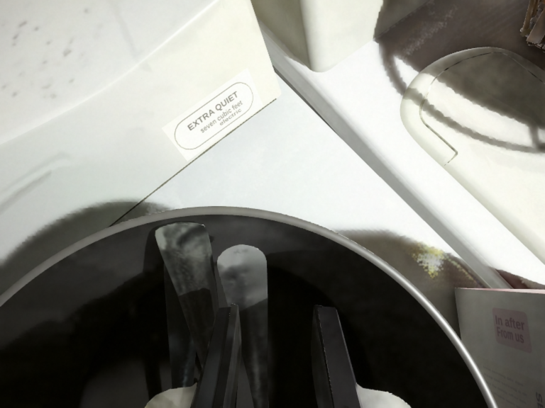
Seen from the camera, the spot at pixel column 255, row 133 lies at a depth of 0.237 metres.
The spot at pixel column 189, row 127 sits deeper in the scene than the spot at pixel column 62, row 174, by 0.033 metres.
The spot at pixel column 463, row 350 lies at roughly 0.093 metres from the camera.
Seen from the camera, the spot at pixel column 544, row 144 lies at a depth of 0.218 metres.
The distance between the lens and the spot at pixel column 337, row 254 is 0.111 metres.
